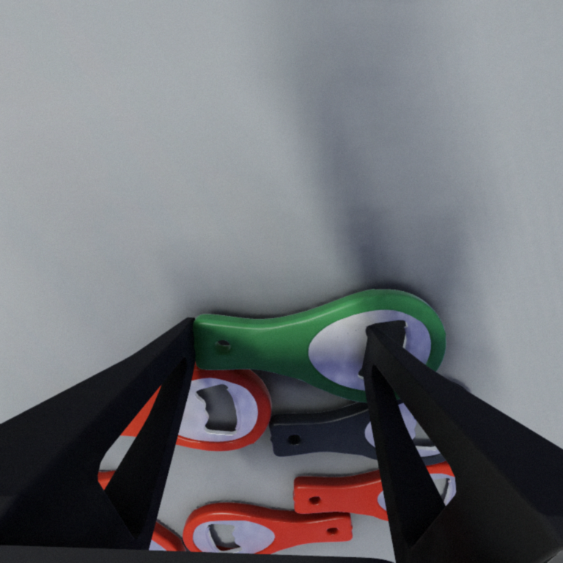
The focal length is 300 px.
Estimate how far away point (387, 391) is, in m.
0.103
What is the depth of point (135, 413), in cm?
7.1
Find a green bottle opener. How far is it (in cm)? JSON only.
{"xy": [262, 344], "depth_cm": 11.2}
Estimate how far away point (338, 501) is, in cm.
15.6
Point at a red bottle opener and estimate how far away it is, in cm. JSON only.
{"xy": [350, 497], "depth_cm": 15.5}
